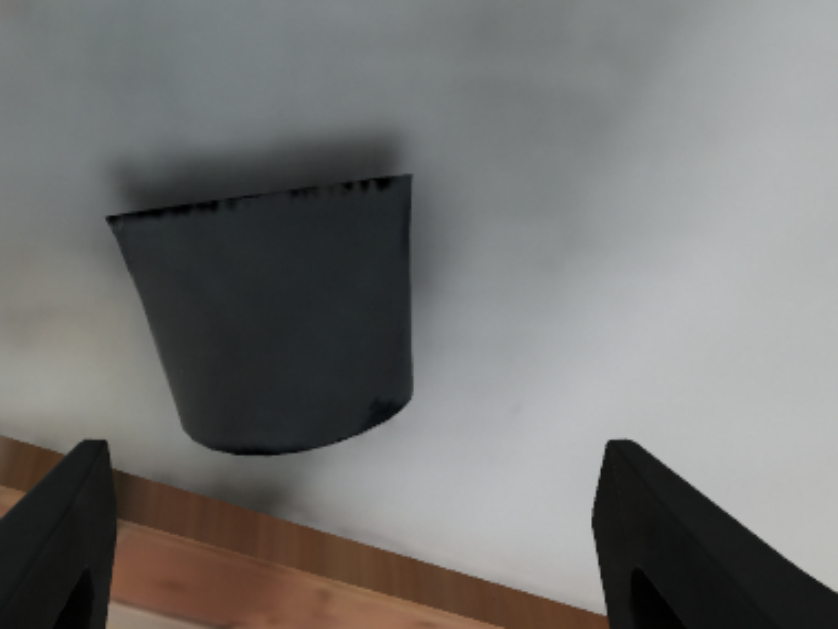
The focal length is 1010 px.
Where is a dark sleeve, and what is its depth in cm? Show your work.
Location: (216, 280)
Endpoints: (258, 193), (295, 452)
Size in the image = sqrt((295 - 258)^2 + (452 - 193)^2) = 262 px
Real size: about 3.5 cm
Depth = focal length * real size / size in the image = 1010 * 3.5 / 262 = 13.5 cm
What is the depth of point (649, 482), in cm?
10.7
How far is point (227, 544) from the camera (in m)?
0.173
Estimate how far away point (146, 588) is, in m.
0.179
